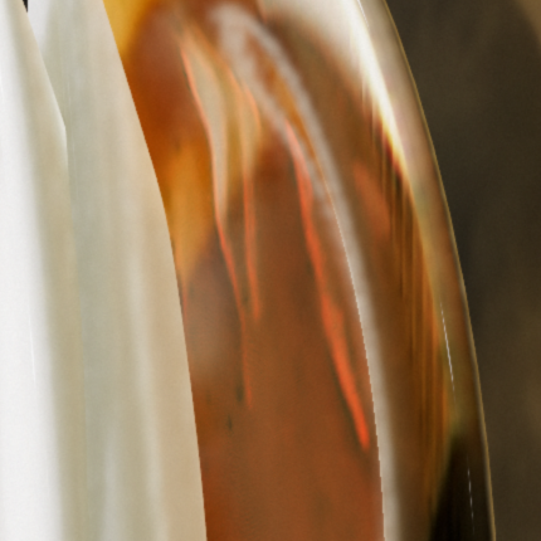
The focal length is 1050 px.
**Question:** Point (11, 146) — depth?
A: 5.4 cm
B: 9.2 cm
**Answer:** B

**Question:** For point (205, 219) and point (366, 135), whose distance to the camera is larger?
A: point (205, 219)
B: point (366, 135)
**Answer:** A

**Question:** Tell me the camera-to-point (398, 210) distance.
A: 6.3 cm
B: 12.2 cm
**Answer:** B

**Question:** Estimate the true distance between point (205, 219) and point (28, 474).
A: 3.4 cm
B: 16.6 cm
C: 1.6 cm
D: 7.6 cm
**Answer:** D

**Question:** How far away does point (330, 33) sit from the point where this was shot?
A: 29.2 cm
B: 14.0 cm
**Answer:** B

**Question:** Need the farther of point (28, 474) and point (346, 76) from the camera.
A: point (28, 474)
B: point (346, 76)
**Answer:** A

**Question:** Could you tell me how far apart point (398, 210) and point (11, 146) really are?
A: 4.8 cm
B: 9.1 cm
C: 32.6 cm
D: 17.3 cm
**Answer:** A

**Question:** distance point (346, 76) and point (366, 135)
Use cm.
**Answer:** 1.0 cm

